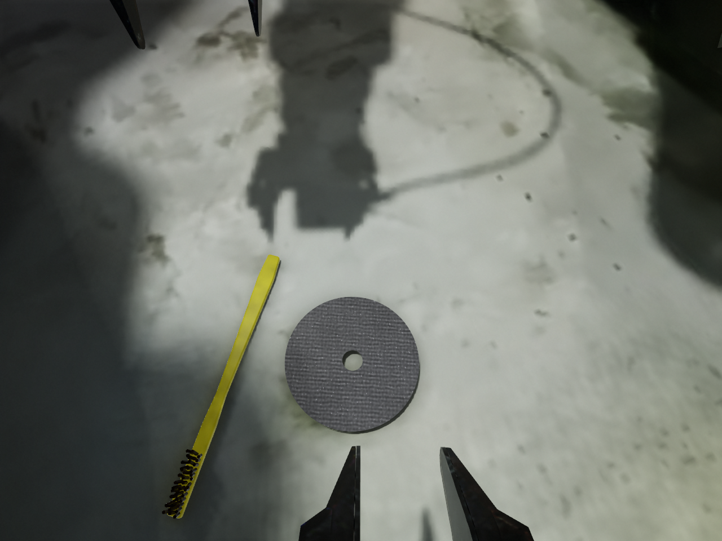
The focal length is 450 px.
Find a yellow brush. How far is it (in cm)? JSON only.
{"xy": [272, 265], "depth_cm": 38.4}
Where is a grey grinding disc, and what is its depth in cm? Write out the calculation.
Pixel: (339, 318)
Edges: (284, 364), (419, 364)
Apparent size = 419 − 284 = 135 px
Actual size ≈ 10.4 cm
Depth = focal length × actual size / apparent size = 450 × 10.4 / 135 = 34.7 cm
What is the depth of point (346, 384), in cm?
34.7
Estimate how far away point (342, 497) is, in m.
0.104
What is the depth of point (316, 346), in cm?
35.7
